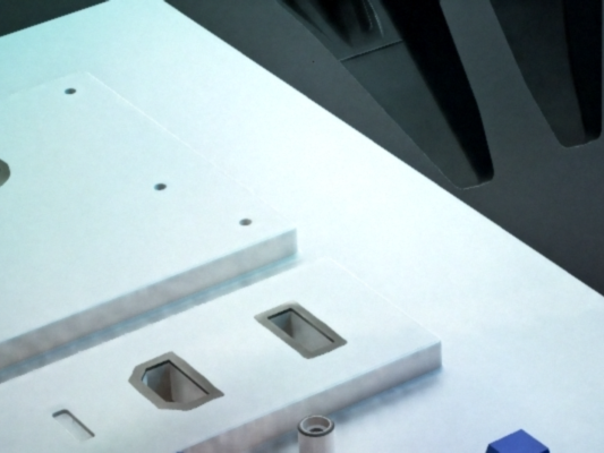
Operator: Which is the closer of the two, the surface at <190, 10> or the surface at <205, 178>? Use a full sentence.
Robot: Looking at the surface at <190, 10> and the surface at <205, 178>, what sits nearer the lens is the surface at <205, 178>.
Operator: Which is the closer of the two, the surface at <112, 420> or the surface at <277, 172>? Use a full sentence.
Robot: Looking at the surface at <112, 420> and the surface at <277, 172>, what sits nearer the lens is the surface at <112, 420>.
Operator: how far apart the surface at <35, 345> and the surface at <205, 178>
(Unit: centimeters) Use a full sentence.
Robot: From the surface at <35, 345> to the surface at <205, 178> it is 8.1 centimetres.
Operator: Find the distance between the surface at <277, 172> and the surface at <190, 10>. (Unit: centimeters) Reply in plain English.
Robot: Straight-line distance, the surface at <277, 172> to the surface at <190, 10>: 11.5 centimetres.
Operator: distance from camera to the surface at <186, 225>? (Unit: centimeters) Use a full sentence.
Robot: Measured from the camera, the surface at <186, 225> is 75.7 centimetres away.
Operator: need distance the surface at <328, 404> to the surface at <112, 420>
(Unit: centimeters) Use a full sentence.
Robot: The straight-line distance between the surface at <328, 404> and the surface at <112, 420> is 5.1 centimetres.
